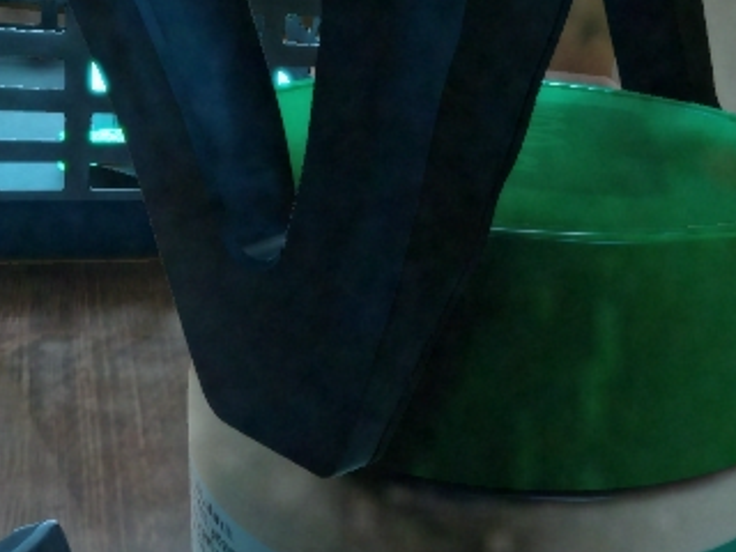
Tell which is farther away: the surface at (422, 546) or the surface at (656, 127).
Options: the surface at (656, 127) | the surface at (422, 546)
the surface at (656, 127)

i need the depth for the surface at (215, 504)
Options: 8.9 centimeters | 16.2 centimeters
8.9 centimeters

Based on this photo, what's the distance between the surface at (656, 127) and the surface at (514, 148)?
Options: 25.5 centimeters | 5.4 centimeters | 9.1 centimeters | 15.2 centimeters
5.4 centimeters

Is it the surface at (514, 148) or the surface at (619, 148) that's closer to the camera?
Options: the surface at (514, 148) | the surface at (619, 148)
the surface at (514, 148)

